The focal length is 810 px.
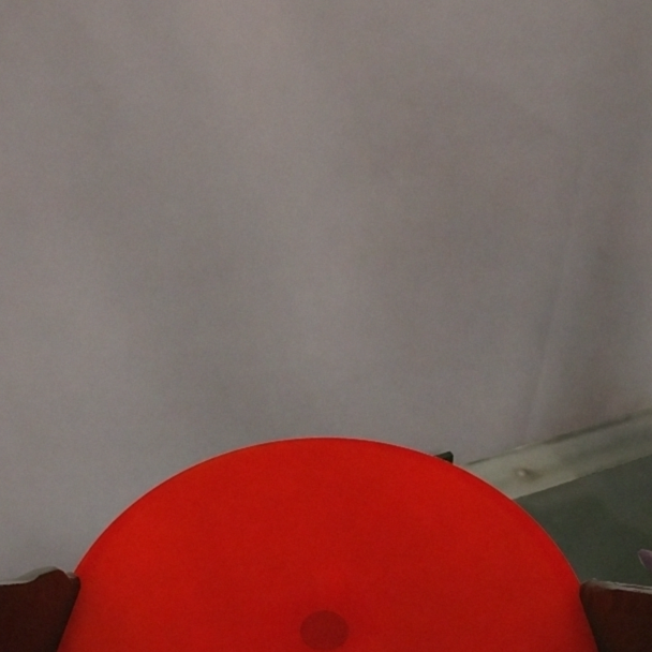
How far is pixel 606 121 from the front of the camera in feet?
1.516

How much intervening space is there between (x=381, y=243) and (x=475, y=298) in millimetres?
81

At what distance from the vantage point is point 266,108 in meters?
0.384

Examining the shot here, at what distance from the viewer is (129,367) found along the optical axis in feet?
1.400

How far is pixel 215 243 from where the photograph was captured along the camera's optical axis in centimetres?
40.9

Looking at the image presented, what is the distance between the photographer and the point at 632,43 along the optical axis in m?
0.442

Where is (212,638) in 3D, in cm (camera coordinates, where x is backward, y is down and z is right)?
(-11.3, 4.4, -1.6)

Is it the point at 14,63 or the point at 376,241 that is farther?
the point at 376,241

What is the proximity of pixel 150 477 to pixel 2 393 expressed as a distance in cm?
10.2

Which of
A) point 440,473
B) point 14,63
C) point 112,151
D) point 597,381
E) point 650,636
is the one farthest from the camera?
point 597,381

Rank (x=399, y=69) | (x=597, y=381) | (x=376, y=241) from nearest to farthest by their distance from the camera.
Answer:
(x=399, y=69) < (x=376, y=241) < (x=597, y=381)

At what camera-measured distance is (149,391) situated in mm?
439

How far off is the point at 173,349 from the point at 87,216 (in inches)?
3.42

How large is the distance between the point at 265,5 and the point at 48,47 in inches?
3.66

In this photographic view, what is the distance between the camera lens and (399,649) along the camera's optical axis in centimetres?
11.2

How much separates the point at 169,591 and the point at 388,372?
38.4 cm

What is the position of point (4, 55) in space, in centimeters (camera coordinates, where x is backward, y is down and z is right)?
(-33.2, -10.8, -12.8)

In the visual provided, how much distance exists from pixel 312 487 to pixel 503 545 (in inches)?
1.28

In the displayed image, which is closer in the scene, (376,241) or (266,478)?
(266,478)

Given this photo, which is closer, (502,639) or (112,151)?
(502,639)

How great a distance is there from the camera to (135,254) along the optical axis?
396 mm

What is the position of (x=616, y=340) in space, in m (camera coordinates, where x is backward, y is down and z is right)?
(-0.562, 0.010, 0.201)

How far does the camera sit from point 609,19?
1.408 feet
